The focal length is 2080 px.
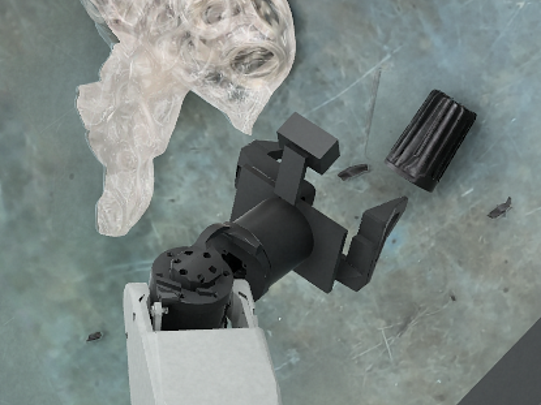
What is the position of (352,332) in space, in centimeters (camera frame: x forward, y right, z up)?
(178.4, 7.0, -11.2)

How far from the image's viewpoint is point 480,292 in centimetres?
173.6

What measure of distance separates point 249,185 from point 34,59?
38.5 centimetres

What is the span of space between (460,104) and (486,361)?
8.56 inches

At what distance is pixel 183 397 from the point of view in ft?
4.779

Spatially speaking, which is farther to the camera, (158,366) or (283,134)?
(283,134)

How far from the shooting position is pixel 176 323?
152.9 centimetres

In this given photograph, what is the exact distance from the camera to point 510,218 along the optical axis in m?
1.729

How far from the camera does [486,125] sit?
1743 millimetres

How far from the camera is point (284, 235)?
1.591m

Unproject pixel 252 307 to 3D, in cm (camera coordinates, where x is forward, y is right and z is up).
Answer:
(154.0, -1.3, -7.8)

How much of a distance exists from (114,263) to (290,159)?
36.6 centimetres

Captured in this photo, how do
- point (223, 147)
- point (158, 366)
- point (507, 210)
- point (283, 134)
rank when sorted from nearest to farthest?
1. point (158, 366)
2. point (283, 134)
3. point (507, 210)
4. point (223, 147)

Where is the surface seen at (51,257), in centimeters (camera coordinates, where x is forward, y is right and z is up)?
(191.7, -20.1, -5.0)

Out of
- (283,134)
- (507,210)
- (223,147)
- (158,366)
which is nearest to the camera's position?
(158,366)

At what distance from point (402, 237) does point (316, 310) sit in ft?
0.332

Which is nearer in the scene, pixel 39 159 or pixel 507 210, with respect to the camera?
pixel 507 210

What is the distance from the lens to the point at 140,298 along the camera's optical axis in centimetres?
154.5

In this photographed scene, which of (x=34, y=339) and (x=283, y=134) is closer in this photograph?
(x=283, y=134)

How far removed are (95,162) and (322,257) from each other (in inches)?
14.08

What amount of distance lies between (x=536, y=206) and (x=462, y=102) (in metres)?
0.111

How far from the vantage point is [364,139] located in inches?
70.46

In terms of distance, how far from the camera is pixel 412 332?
1.760m
